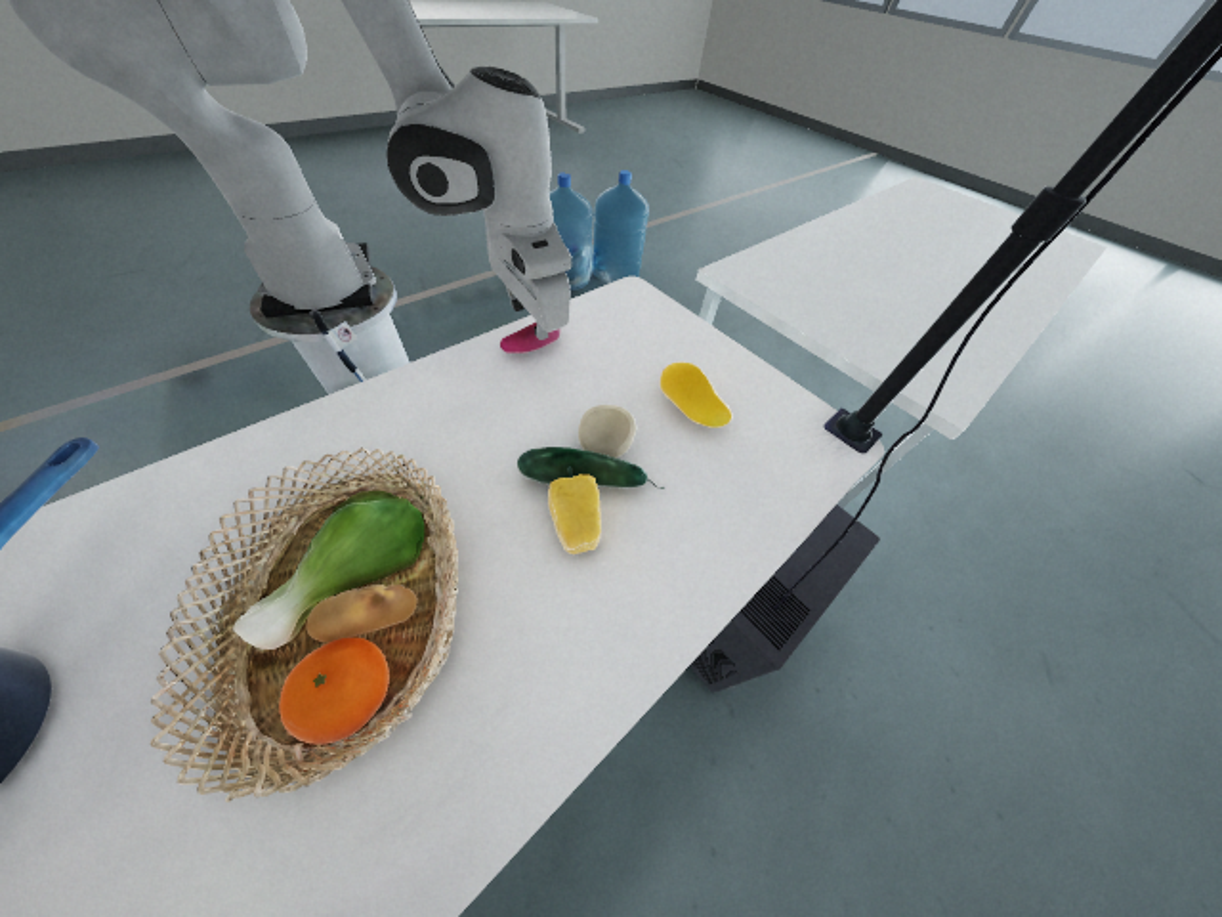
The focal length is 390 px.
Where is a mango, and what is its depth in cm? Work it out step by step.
Pixel: (688, 394)
Endpoints: (666, 365), (725, 424)
Span in pixels = √((725 - 666)² + (424 - 365)²) = 83 px
True span ≈ 13.0 cm
Depth = focal length × true span / span in pixels = 390 × 13.0 / 83 = 61.1 cm
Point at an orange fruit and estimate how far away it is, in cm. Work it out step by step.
Pixel: (344, 703)
Endpoints: (301, 659), (366, 723)
Span in pixels = √((366 - 301)² + (723 - 659)²) = 91 px
True span ≈ 7.6 cm
Depth = focal length × true span / span in pixels = 390 × 7.6 / 91 = 32.6 cm
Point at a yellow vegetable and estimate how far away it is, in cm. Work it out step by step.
Pixel: (579, 499)
Endpoints: (570, 466), (578, 551)
Span in pixels = √((578 - 570)² + (551 - 466)²) = 85 px
True span ≈ 10.3 cm
Depth = focal length × true span / span in pixels = 390 × 10.3 / 85 = 47.3 cm
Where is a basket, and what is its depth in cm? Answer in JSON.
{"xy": [262, 746], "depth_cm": 33.0}
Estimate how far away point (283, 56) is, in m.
0.49
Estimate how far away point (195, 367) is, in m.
1.58
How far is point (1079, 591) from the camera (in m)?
1.33
